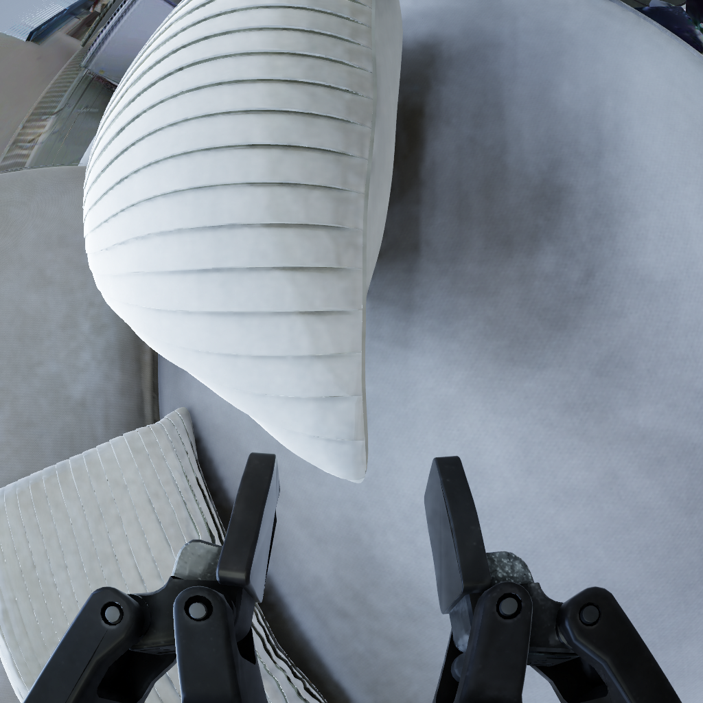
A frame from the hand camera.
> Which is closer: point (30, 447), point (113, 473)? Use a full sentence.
Comparing how far point (30, 447) and point (113, 473) are from the camera, the nearer is point (113, 473).
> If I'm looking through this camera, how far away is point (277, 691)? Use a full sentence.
From the look of it, point (277, 691) is 152 mm from the camera.
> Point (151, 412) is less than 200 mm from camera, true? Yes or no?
No.
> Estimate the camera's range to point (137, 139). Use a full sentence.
From where the picture was taken, point (137, 139) is about 100 mm away.
